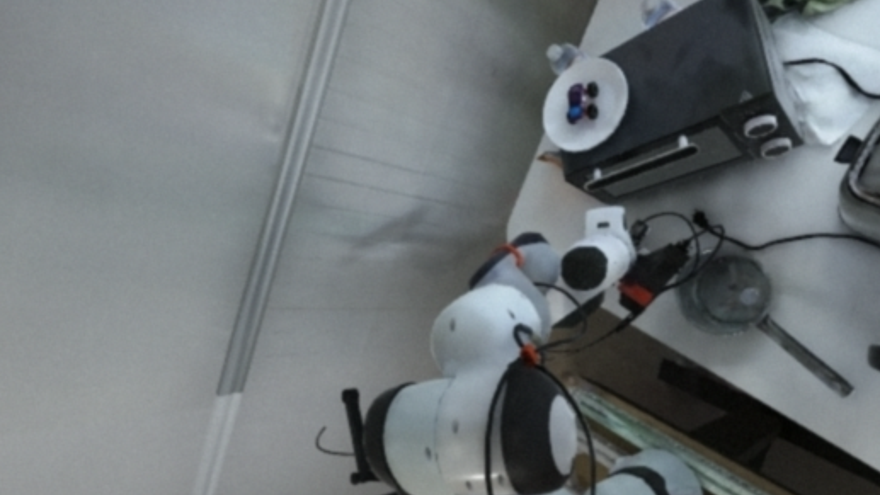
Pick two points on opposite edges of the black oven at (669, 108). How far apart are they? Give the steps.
Actual size ~ 28.4 cm
Edge pixels: (646, 30), (691, 179)
Size in pixels = sqrt((691 - 646)**2 + (179 - 30)**2) = 156 px
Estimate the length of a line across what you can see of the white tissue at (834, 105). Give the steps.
Actual size ~ 12.9 cm
Edge pixels: (823, 63), (842, 134)
Size in pixels = sqrt((842 - 823)**2 + (134 - 63)**2) = 73 px
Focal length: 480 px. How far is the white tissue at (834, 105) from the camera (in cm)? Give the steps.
Distance = focal length * actual size / size in pixels = 480 * 12.9 / 73 = 84.8 cm
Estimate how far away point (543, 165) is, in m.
1.21
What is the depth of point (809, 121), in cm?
80.4
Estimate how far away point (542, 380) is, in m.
0.44
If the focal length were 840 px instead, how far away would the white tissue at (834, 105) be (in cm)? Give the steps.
Distance = focal length * actual size / size in pixels = 840 * 12.9 / 73 = 148.4 cm
